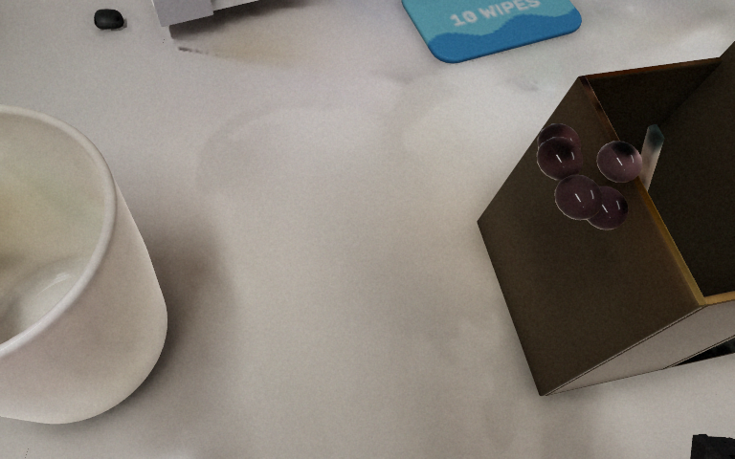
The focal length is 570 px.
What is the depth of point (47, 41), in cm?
30.2
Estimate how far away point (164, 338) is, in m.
0.221
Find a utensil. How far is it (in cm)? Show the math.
Position in the image: (564, 167)
Opposite edges: (539, 133), (611, 229)
Apparent size = sqrt((611 - 539)**2 + (229 - 133)**2) = 120 px
Actual size ~ 3.3 cm
Depth = focal length * actual size / apparent size = 570 * 3.3 / 120 = 15.7 cm
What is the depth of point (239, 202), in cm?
26.2
